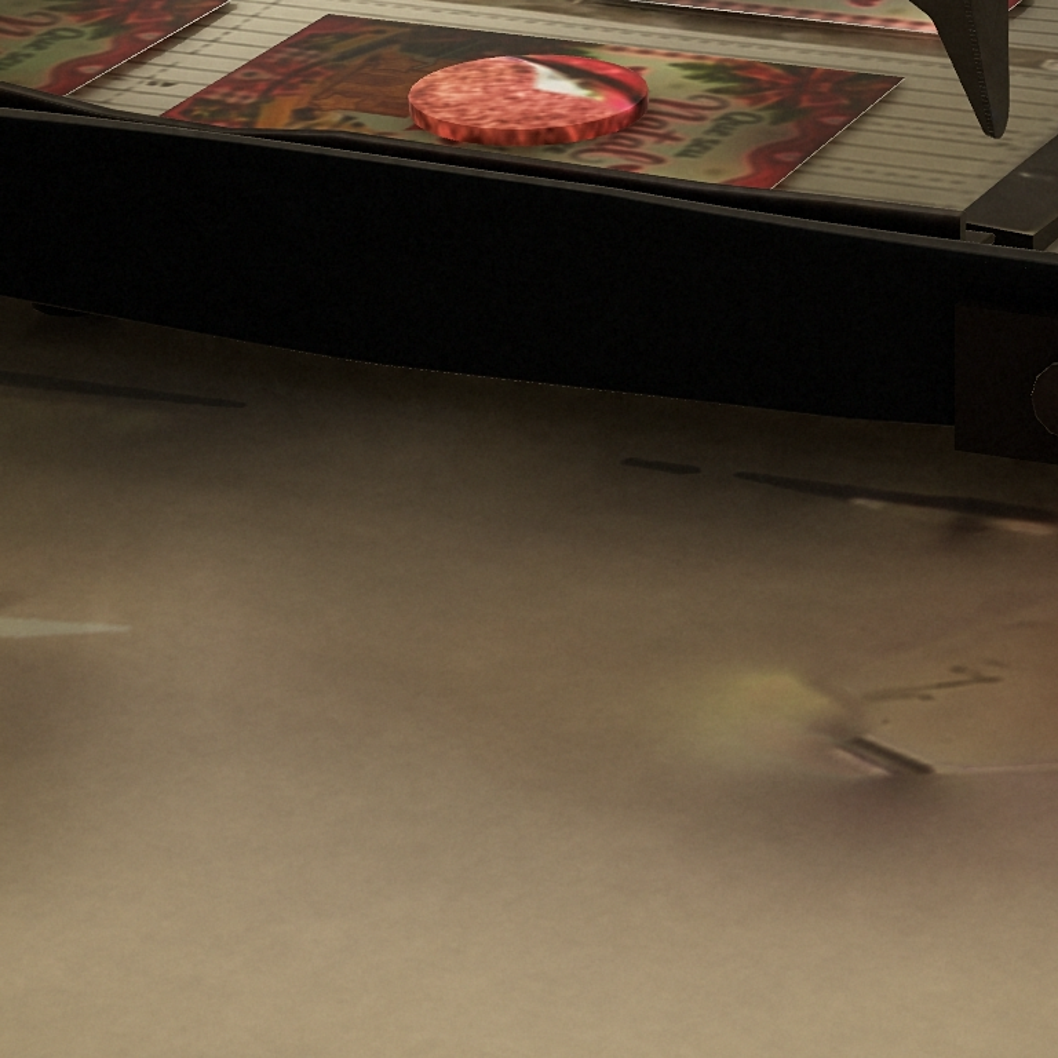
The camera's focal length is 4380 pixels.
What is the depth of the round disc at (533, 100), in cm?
97.1
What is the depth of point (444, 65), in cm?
99.9
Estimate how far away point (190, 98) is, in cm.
98.1
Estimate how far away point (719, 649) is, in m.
0.807
